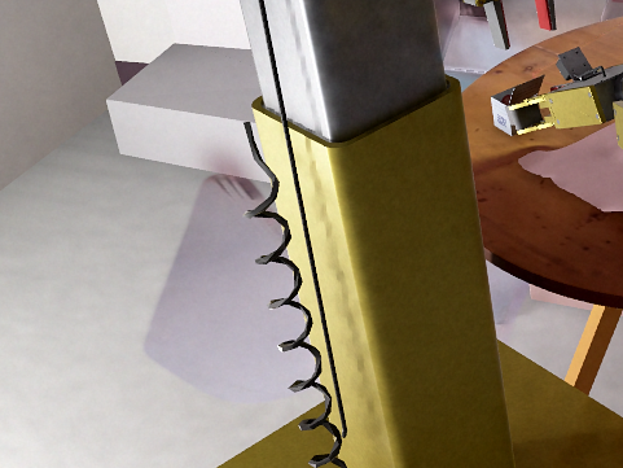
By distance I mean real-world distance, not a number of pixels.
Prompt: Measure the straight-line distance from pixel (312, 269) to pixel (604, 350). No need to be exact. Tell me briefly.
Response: As the crow flies, pixel (312, 269) to pixel (604, 350) is 0.8 meters.

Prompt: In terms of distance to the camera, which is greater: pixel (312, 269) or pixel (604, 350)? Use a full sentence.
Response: From the camera's viewpoint, the farther of pixel (312, 269) and pixel (604, 350) is pixel (604, 350).

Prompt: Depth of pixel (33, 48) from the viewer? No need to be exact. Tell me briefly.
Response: Pixel (33, 48) appears at a camera distance of 2.8 meters.

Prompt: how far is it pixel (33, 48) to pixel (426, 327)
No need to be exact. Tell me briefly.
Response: The distance separating pixel (33, 48) and pixel (426, 327) is roughly 1.9 meters.

